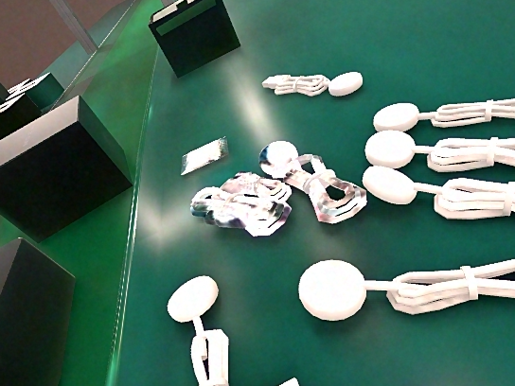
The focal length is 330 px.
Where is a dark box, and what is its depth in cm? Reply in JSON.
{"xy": [215, 43], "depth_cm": 48.2}
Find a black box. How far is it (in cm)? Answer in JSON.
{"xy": [35, 171], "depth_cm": 29.8}
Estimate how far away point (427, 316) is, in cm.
13.0
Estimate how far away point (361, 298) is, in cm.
13.0
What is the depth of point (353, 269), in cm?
14.0
